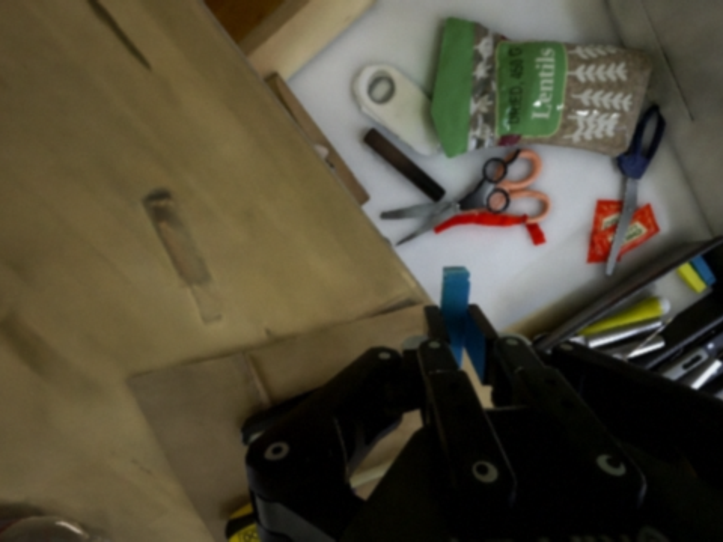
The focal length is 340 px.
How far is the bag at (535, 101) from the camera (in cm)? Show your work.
True span ~ 20.3 cm
Endpoints: (435, 84), (636, 119)
Apparent span = sqrt((636 - 435)**2 + (119 - 84)**2) = 204 px
Distance = focal length * true span / apparent span = 340 * 20.3 / 204 = 33.8 cm
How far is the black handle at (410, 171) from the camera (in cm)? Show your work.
True span ~ 10.4 cm
Endpoints: (367, 133), (441, 198)
Apparent span = sqrt((441 - 367)**2 + (198 - 133)**2) = 98 px
Distance = focal length * true span / apparent span = 340 * 10.4 / 98 = 36.1 cm
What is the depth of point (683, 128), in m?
0.369
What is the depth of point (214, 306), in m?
0.219
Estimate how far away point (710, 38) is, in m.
0.290
